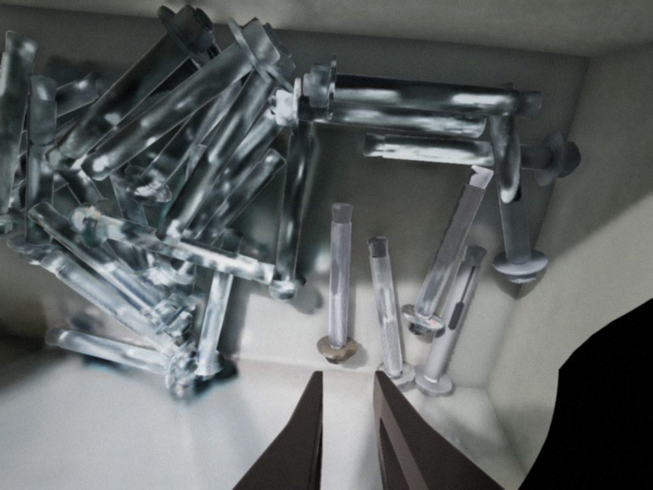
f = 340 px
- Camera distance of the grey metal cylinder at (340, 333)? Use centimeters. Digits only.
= 17.7
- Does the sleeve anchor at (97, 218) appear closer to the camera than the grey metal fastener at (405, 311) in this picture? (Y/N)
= Y
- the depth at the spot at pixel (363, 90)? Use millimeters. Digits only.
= 121
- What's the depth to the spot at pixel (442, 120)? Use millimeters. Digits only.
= 135
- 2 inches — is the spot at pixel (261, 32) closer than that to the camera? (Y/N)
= N
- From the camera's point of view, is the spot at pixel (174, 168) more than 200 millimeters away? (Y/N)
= N
